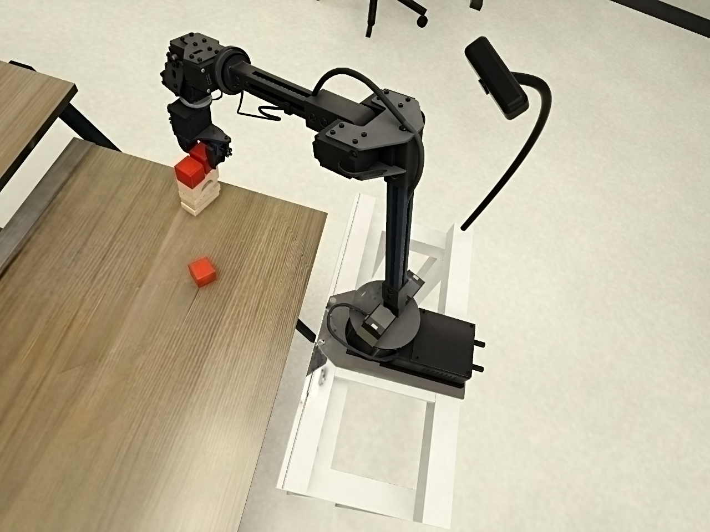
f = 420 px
The picture puts the red cube seen at 185,174 at a depth of 59.7 cm.
The distance from the wooden arch block seen at 212,174 to point 368,353 is 36.8 cm.
The wooden arch block seen at 212,174 appears at a camera distance of 65.3 cm.
The nearer to the camera, of point 389,179 and point 368,353, is point 389,179.
From the lens, point 325,484 is about 58.9 cm away.
Depth comparison of point 429,234 and point 501,60: the farther is point 429,234.
